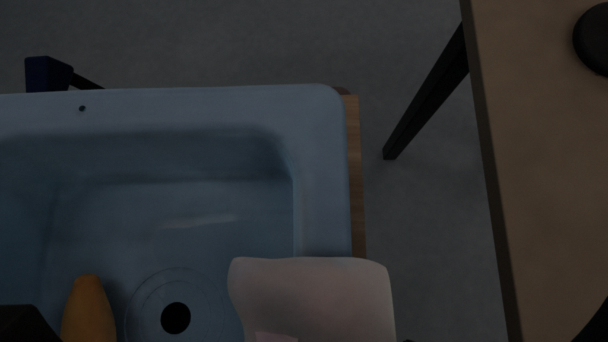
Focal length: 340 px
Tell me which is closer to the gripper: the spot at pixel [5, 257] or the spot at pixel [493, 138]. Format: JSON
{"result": "spot at pixel [5, 257]"}
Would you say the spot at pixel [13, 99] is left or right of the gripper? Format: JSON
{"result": "left"}
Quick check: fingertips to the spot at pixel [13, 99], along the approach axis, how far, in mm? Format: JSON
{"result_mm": 79}
